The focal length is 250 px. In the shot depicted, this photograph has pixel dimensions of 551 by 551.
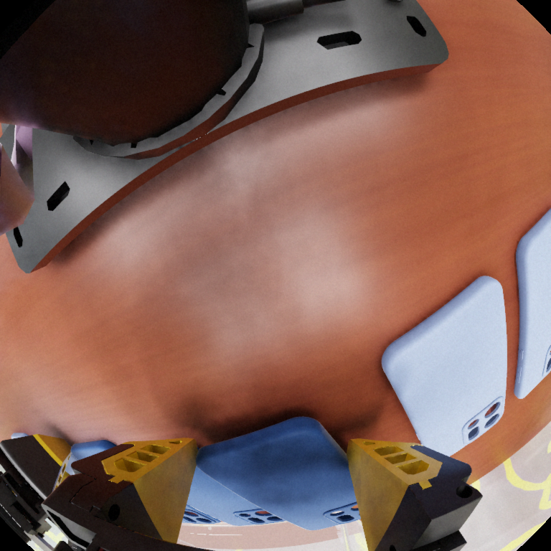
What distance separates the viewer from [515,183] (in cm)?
8.1

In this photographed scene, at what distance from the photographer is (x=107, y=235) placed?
8.8cm

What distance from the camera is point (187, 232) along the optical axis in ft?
0.290

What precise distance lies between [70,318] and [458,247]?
0.627 ft

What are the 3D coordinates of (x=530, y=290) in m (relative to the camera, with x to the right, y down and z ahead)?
(0.141, 0.009, 0.088)

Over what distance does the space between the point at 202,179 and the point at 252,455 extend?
0.122 meters

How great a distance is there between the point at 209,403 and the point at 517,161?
0.204 meters

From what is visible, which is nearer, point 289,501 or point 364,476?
point 364,476

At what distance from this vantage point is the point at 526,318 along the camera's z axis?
96 mm

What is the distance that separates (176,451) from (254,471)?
44 millimetres

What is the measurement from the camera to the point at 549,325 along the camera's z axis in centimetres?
9.6

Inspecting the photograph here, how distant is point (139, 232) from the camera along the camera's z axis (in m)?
0.088

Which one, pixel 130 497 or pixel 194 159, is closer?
pixel 130 497

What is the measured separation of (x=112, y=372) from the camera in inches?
4.29

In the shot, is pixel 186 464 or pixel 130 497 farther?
pixel 186 464

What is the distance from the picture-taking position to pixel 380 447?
0.089 meters

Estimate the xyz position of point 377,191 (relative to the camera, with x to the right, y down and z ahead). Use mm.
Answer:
(38, -31, 85)

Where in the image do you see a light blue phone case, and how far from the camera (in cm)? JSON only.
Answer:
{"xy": [465, 349], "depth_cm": 9.6}
